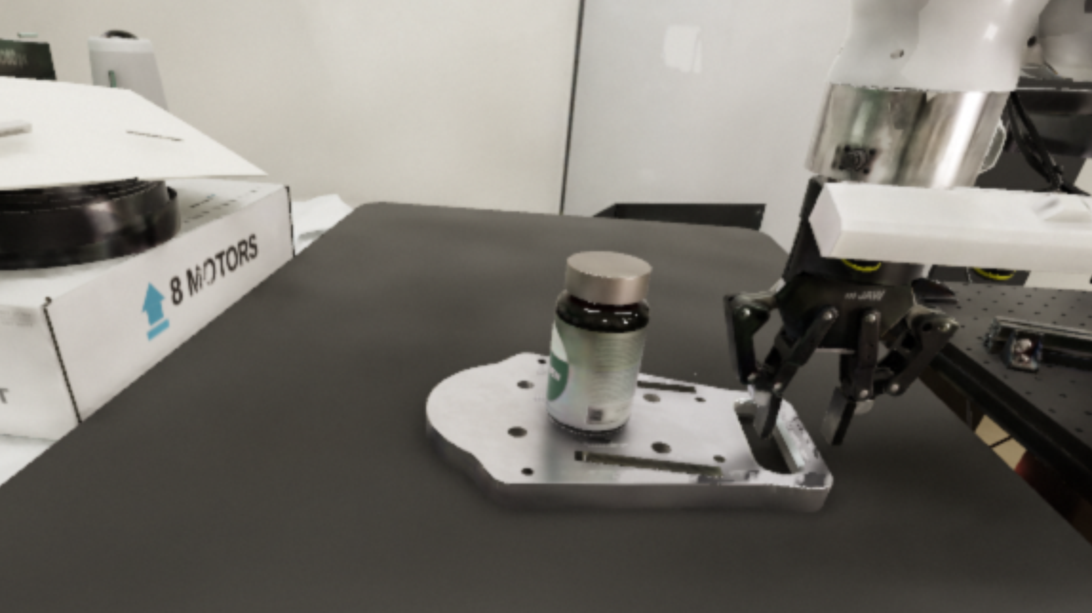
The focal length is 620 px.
width (the bottle at pixel x=592, y=341): 6.1 centimeters
the bottle at pixel x=592, y=341 camera depth: 39.8 centimeters
the metal plate at pixel x=710, y=446 z distance from camera: 43.1 centimeters
